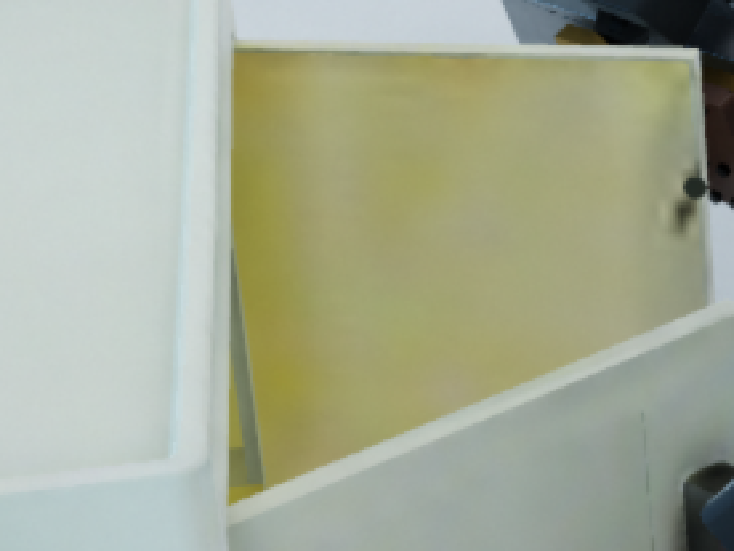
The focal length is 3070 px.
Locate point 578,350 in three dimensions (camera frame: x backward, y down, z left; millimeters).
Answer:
(-796, 19, -55)

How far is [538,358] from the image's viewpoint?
801 mm

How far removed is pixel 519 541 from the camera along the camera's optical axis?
60.6cm

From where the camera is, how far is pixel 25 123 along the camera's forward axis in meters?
0.710

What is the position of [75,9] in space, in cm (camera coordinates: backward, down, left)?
(-77.9, -6.8, 7.4)

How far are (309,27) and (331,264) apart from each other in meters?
0.477

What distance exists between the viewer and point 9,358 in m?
0.596

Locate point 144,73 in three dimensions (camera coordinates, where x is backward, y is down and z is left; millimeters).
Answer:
(-732, -48, 53)

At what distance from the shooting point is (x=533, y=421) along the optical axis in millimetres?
598

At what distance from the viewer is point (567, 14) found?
86.0cm

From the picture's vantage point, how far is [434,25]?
1263mm

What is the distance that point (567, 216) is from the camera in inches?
30.74

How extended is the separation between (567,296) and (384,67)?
76 millimetres

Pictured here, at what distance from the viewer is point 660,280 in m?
0.780
